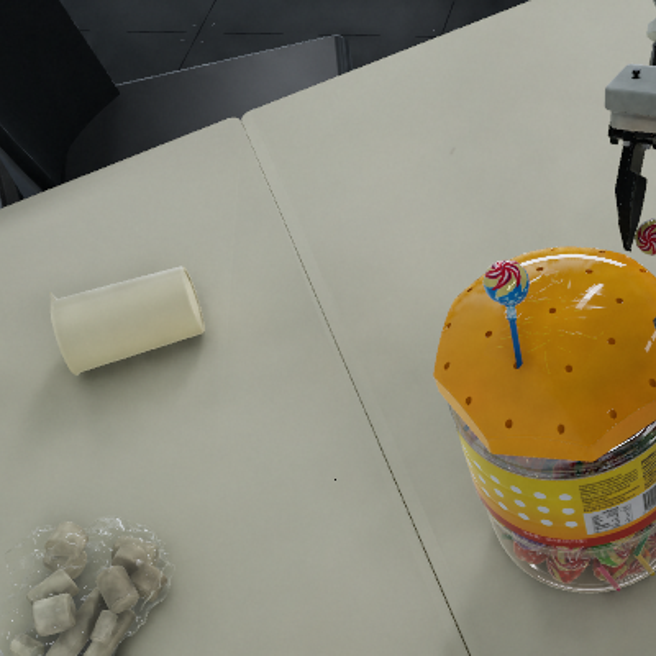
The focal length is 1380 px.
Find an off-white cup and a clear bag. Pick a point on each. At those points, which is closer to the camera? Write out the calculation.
Off-white cup: at (146, 325), depth ≈ 108.7 cm
Clear bag: at (125, 576), depth ≈ 95.0 cm
Depths: 95.0 < 108.7
Answer: clear bag
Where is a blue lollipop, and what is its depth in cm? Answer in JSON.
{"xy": [496, 281], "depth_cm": 71.8}
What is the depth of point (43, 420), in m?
1.102
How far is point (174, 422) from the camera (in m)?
1.076
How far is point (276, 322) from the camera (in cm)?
112.2
